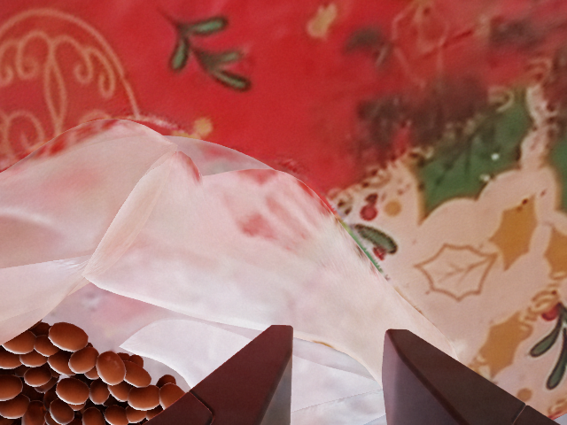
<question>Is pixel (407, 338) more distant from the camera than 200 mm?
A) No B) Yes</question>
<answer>A)</answer>
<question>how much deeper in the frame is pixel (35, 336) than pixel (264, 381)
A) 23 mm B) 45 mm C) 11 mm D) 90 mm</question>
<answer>D)</answer>
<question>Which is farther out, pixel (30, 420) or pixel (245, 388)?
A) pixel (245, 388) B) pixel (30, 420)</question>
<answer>B)</answer>
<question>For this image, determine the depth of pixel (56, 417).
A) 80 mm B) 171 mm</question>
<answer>B)</answer>
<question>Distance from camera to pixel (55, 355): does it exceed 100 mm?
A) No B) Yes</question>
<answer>B)</answer>
